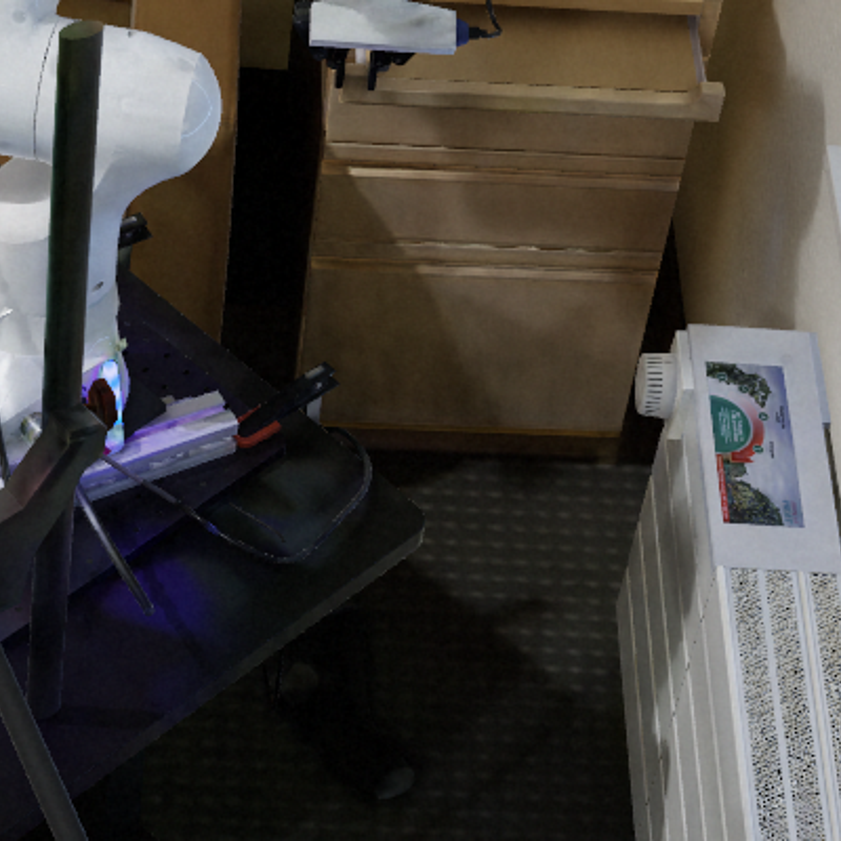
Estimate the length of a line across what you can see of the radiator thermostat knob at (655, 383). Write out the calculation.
Real span ≈ 6.0 cm
Edge pixels: (655, 353), (655, 415)
Apparent span = 415 − 353 = 62 px
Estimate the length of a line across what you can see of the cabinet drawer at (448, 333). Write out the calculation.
Real span ≈ 38.5 cm
Edge pixels: (303, 325), (641, 345)
Apparent span = √((641 − 303)² + (345 − 325)²) = 339 px
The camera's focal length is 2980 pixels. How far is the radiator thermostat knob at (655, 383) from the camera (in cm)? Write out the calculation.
Depth = focal length × real span / apparent span = 2980 × 6.0 / 62 = 288.4 cm
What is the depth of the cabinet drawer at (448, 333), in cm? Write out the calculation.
Depth = focal length × real span / apparent span = 2980 × 38.5 / 339 = 338.4 cm
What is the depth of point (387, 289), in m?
3.29
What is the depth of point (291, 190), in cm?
362.2
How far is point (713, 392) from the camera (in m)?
2.83
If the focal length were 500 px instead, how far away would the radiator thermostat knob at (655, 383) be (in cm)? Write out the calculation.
Depth = focal length × real span / apparent span = 500 × 6.0 / 62 = 48.4 cm
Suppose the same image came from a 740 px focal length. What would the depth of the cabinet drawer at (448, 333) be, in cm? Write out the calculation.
Depth = focal length × real span / apparent span = 740 × 38.5 / 339 = 84.0 cm
